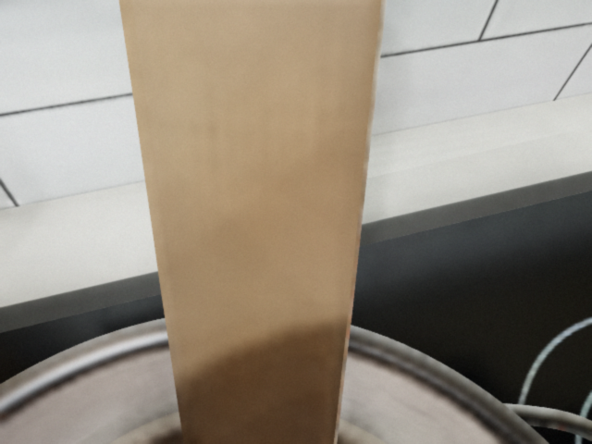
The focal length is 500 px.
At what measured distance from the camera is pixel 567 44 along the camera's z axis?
0.170 m

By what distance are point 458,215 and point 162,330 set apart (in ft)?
0.362

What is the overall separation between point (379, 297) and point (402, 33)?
0.076 metres

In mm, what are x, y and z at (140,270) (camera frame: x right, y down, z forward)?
(-45, 14, 146)

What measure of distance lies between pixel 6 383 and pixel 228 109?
2.57 inches

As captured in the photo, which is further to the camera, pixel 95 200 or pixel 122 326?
pixel 95 200

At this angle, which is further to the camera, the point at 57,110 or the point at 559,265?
the point at 559,265

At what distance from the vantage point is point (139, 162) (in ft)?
0.506

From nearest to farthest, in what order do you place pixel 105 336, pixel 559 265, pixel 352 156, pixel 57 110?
pixel 352 156 < pixel 105 336 < pixel 57 110 < pixel 559 265

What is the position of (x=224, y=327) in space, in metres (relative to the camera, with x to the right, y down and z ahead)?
(-0.006, 0.009, 0.041)

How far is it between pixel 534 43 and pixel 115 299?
15.3 cm

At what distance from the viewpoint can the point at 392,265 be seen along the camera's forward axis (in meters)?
0.148

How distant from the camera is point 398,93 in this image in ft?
0.540

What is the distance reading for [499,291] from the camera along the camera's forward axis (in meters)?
0.145

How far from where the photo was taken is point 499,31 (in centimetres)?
15.5

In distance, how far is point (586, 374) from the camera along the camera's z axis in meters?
0.134

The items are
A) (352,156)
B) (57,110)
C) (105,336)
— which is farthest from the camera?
(57,110)

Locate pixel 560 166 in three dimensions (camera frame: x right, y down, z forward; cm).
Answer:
(9.4, -2.0, 17.8)

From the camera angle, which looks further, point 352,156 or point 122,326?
point 122,326

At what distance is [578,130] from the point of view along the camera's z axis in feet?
0.617

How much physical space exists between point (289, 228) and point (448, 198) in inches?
5.59

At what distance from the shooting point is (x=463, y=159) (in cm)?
17.7

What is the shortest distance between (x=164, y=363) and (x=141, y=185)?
0.089m
